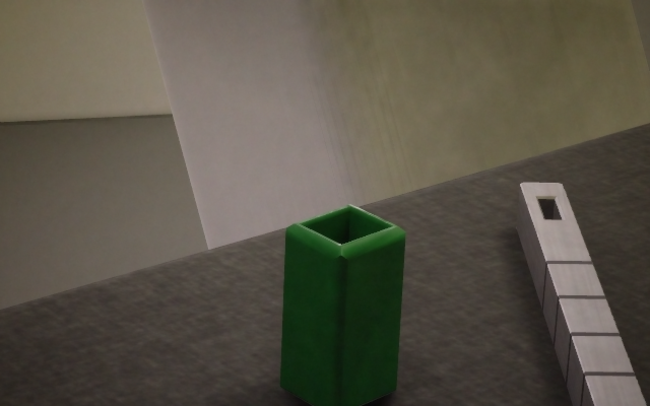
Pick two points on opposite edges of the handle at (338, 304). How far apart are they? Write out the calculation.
Physical size: about 2.7 cm
Edge pixels: (283, 302), (401, 308)
Size in pixels = sqrt((401 - 283)^2 + (308 - 302)^2) = 118 px
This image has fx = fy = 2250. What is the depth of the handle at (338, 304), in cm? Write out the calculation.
Depth = focal length * physical size / size in pixels = 2250 * 2.7 / 118 = 51.5 cm
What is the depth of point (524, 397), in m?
0.538
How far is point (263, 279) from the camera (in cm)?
59.1
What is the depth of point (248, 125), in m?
0.803
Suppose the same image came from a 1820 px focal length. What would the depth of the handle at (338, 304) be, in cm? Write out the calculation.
Depth = focal length * physical size / size in pixels = 1820 * 2.7 / 118 = 41.6 cm
